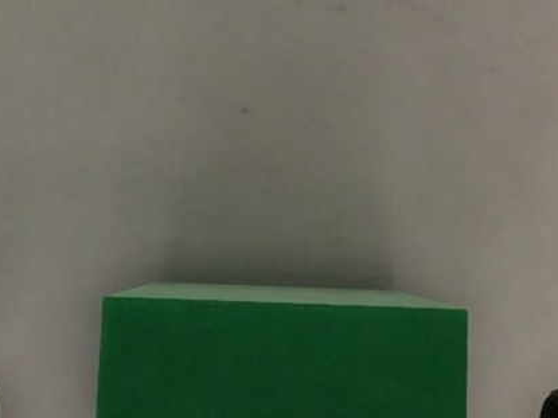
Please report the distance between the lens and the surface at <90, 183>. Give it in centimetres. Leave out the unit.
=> 14.4
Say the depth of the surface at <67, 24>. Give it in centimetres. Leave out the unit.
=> 14.6
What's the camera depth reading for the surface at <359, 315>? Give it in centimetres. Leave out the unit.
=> 9.4
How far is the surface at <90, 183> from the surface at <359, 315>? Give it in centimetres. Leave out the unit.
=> 7.3
